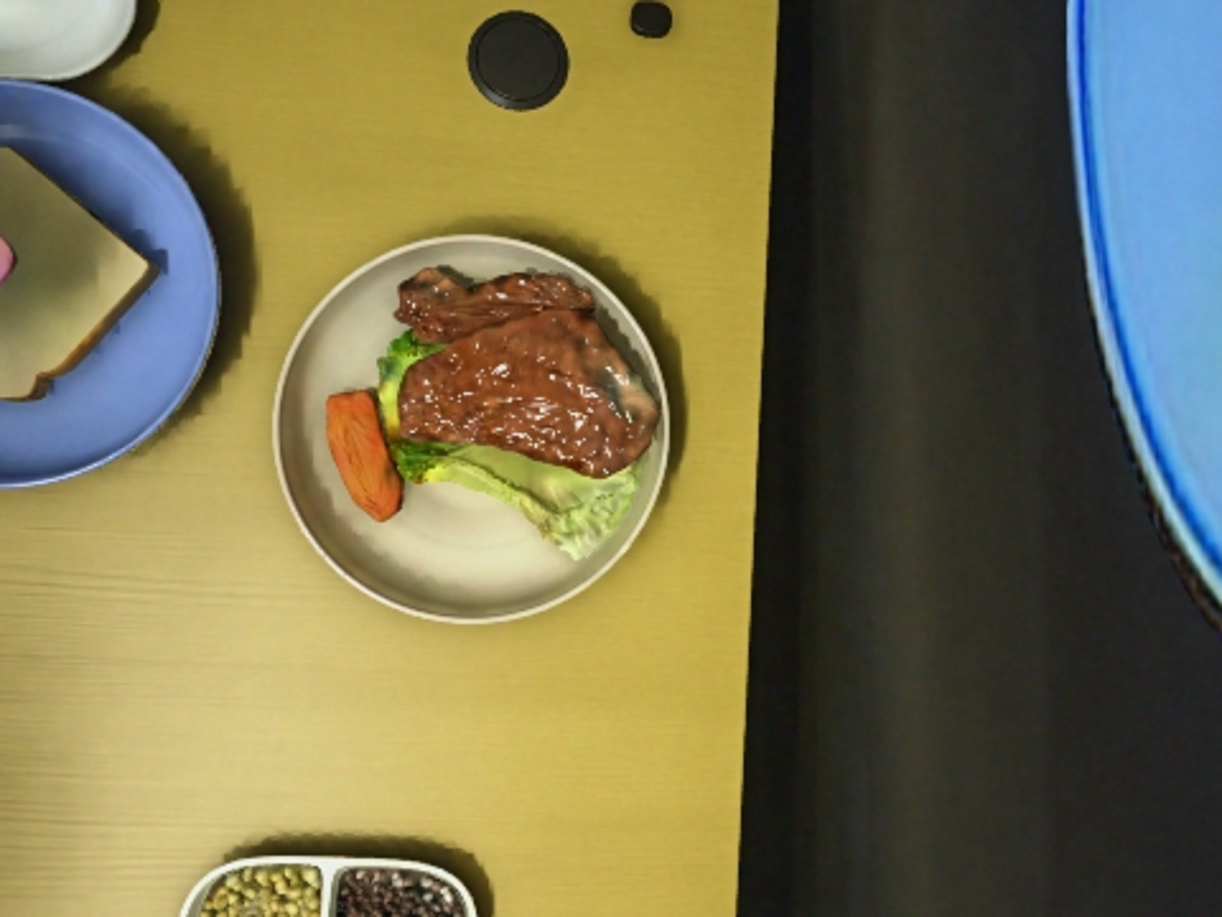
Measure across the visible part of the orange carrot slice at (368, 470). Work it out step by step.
Actual size ≈ 7.4 cm
Edge pixels: (341, 392), (386, 521)
Size in pixels = √((386 - 341)² + (521 - 392)²) = 137 px
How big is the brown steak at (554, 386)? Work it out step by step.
Actual size ≈ 13.3 cm
Edge pixels: (419, 359), (661, 408)
Size in pixels = √((661 - 419)² + (408 - 359)²) = 247 px
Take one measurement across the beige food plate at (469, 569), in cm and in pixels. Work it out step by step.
Actual size ≈ 21.1 cm
Edge pixels: (332, 567), (609, 290)
Size in pixels = √((609 - 332)² + (567 - 290)²) = 392 px
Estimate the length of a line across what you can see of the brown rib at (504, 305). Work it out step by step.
Actual size ≈ 10.5 cm
Edge pixels: (400, 305), (595, 305)
Size in pixels = 595 - 400 = 195 px
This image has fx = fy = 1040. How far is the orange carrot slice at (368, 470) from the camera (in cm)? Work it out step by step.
Distance = focal length × actual size / size in pixels = 1040 × 7.4 / 137 = 56.2 cm
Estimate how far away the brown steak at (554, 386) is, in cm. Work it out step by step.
Distance = focal length × actual size / size in pixels = 1040 × 13.3 / 247 = 56.0 cm
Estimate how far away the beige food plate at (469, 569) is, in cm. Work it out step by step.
Distance = focal length × actual size / size in pixels = 1040 × 21.1 / 392 = 56.0 cm
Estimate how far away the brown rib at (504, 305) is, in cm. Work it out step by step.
Distance = focal length × actual size / size in pixels = 1040 × 10.5 / 195 = 56.0 cm
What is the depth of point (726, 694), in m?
0.603
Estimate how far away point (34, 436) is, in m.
0.547
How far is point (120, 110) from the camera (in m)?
0.564
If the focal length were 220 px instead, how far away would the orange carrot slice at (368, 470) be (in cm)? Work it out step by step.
Distance = focal length × actual size / size in pixels = 220 × 7.4 / 137 = 11.9 cm
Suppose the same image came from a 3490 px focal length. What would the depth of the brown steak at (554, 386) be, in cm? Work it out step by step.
Distance = focal length × actual size / size in pixels = 3490 × 13.3 / 247 = 187.9 cm
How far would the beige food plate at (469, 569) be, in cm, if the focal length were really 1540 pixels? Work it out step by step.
Distance = focal length × actual size / size in pixels = 1540 × 21.1 / 392 = 82.9 cm
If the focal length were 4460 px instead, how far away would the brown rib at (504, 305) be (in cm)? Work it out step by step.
Distance = focal length × actual size / size in pixels = 4460 × 10.5 / 195 = 240.2 cm
